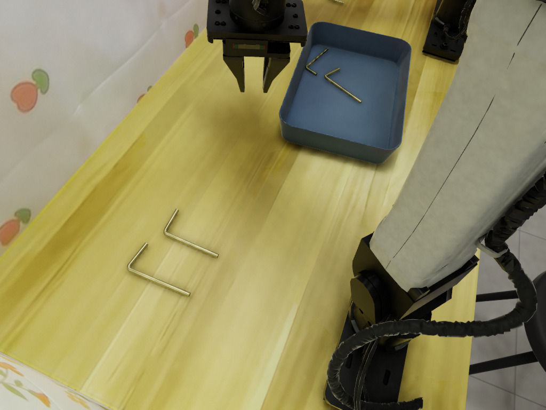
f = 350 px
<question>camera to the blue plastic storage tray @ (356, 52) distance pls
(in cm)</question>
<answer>64.7</answer>
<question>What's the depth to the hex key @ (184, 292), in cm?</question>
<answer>40.2</answer>
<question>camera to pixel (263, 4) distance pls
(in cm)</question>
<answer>32.3</answer>
